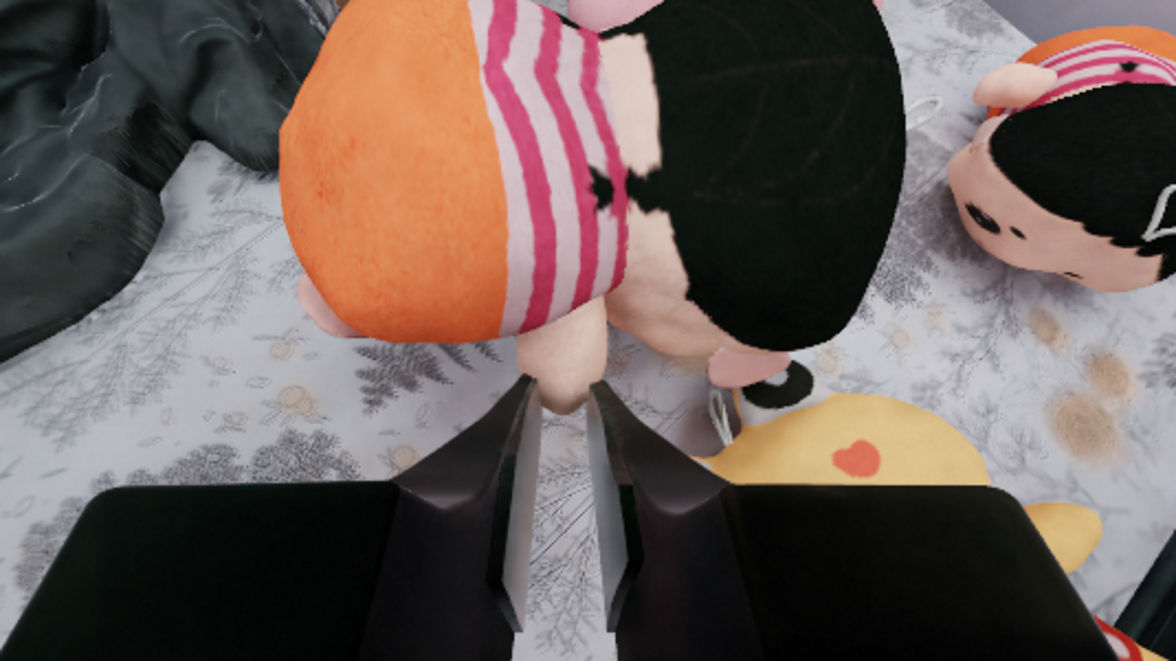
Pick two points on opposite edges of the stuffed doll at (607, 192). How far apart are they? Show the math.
Real span ≈ 14.8 cm
Opposite edges: (281, 198), (901, 188)
Span in the image = √((901 − 281)² + (198 − 188)²) = 620 px
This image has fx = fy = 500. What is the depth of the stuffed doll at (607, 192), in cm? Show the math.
Distance = focal length × real span / span in the image = 500 × 14.8 / 620 = 11.9 cm
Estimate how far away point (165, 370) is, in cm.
23.4
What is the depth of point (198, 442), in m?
0.225
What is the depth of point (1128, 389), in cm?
28.4
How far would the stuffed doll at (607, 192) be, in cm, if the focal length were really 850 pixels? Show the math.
Distance = focal length × real span / span in the image = 850 × 14.8 / 620 = 20.3 cm
